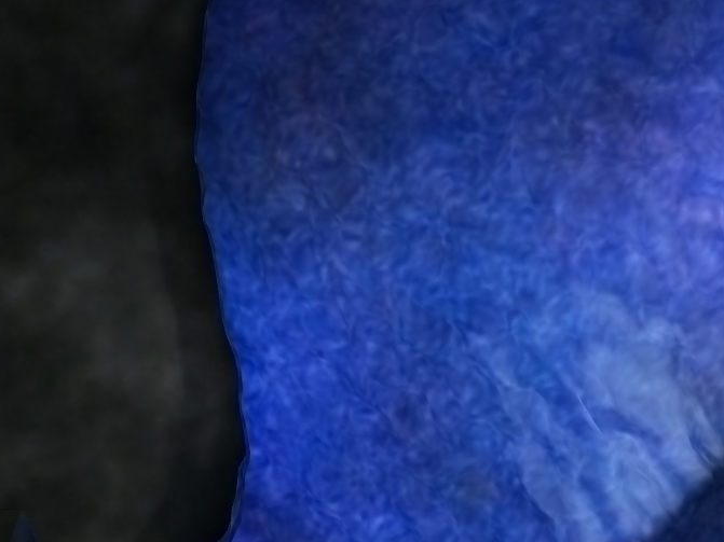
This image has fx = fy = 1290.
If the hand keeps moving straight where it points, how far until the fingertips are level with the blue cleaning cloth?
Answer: 0.014 meters
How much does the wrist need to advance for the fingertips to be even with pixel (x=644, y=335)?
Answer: 0.015 meters
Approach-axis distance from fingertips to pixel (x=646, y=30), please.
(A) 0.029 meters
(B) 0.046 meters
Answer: (A) 0.029 meters
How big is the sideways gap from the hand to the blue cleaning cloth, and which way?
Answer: 0.002 meters to the left
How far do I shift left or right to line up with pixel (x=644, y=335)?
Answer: 0.007 meters to the right
